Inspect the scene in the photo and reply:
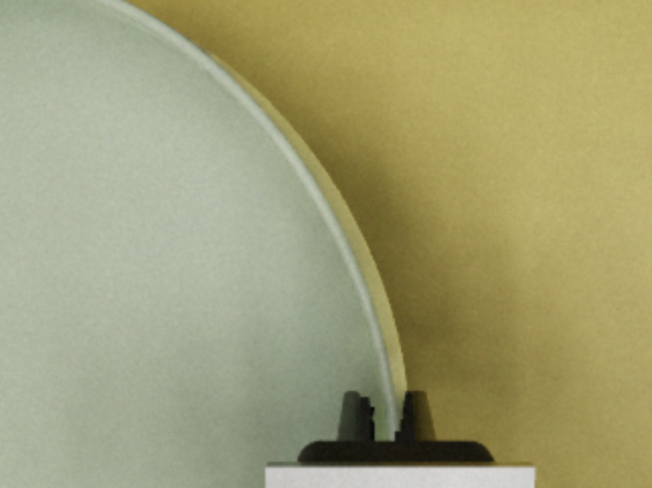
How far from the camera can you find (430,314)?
0.278m

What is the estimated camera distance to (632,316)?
0.259 metres

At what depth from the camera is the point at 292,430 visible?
19.7cm

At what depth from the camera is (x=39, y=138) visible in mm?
218

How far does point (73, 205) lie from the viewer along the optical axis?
216mm

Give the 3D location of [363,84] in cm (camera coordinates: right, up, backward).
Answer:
(1.3, 5.4, -28.0)

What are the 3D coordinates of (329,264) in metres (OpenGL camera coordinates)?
(0.001, -0.005, -0.184)

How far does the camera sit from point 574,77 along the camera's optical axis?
0.853 feet

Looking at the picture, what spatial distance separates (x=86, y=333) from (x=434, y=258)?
119mm

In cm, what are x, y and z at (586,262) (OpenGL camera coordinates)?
(8.7, -0.6, -26.2)

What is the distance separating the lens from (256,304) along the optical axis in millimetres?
196

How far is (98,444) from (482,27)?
179 mm

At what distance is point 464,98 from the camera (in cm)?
27.0

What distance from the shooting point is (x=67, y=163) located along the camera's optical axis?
21.5 cm

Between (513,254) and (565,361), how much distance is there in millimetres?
41
